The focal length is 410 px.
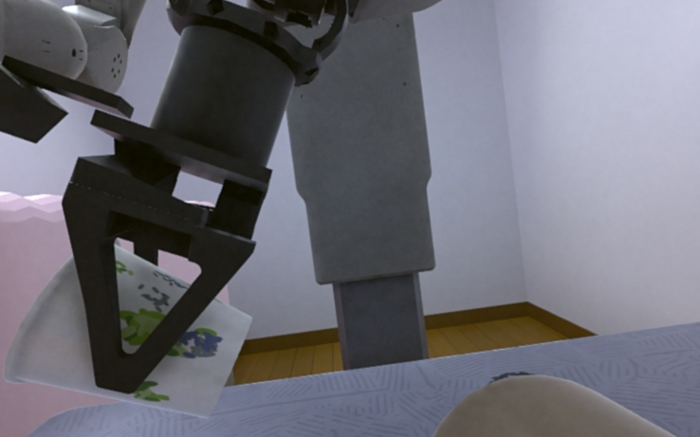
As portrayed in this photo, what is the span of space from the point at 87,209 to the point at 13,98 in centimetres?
7.2

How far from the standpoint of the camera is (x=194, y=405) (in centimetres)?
17.4

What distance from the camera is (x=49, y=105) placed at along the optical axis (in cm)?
18.9

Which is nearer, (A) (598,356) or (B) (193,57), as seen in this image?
(B) (193,57)

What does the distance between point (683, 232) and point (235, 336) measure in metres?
1.798

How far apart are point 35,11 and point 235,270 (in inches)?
16.87

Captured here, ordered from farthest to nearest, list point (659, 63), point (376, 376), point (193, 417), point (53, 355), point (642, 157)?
point (642, 157)
point (659, 63)
point (376, 376)
point (193, 417)
point (53, 355)

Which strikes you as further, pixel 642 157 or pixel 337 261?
pixel 642 157

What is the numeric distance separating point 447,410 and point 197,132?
8.60 inches

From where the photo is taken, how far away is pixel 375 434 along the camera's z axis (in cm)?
23.9

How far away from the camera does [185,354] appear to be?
0.171 m

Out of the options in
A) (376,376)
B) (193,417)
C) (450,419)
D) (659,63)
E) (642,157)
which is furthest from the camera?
(642,157)

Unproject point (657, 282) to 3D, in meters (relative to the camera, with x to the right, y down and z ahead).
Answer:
(1.220, 0.252, 1.623)

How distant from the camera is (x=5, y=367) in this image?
5.98 inches

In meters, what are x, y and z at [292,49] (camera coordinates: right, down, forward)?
(-0.027, -0.078, 0.189)

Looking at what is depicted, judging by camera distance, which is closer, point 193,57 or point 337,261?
point 193,57

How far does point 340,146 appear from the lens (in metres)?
0.537

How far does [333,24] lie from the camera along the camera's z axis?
0.198 metres

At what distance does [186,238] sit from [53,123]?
113 millimetres

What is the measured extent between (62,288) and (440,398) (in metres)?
0.228

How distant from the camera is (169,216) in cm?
14.4

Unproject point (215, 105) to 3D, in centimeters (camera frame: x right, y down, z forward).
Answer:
(-5.7, -4.8, 17.4)

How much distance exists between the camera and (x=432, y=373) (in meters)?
0.311
